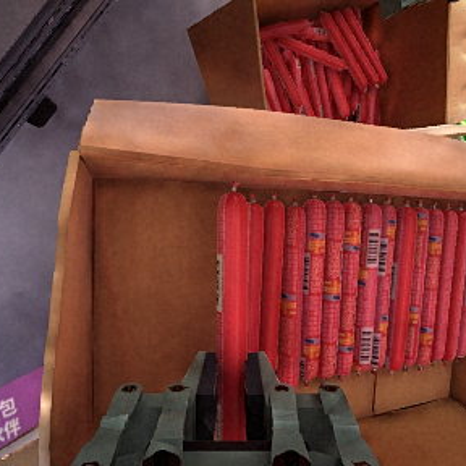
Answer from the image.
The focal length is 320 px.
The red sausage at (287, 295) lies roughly seven centimetres from the fingertips.
